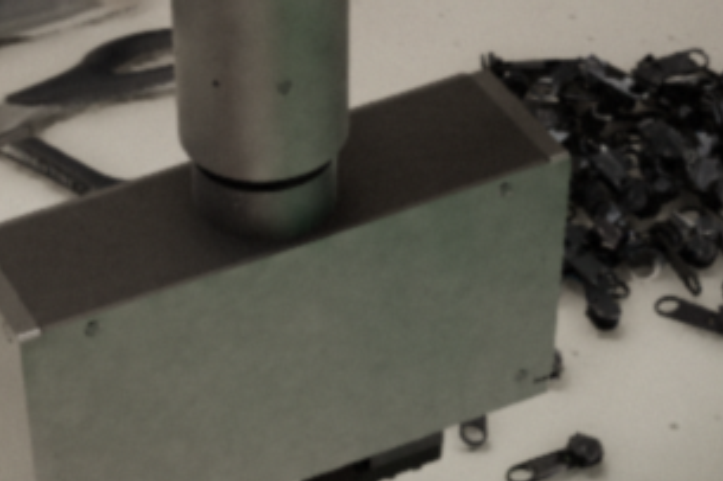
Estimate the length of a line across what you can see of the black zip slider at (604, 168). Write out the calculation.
Physical span ≈ 3.2 cm
Edges: (578, 146), (644, 203)
Span in pixels = √((644 - 578)² + (203 - 146)²) = 87 px
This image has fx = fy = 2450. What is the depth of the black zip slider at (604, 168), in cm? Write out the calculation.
Depth = focal length · physical span / span in pixels = 2450 · 3.2 / 87 = 90.1 cm
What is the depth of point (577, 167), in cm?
88.2
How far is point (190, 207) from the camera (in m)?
0.62
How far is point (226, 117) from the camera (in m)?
0.58
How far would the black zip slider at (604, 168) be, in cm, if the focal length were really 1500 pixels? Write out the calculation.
Depth = focal length · physical span / span in pixels = 1500 · 3.2 / 87 = 55.2 cm
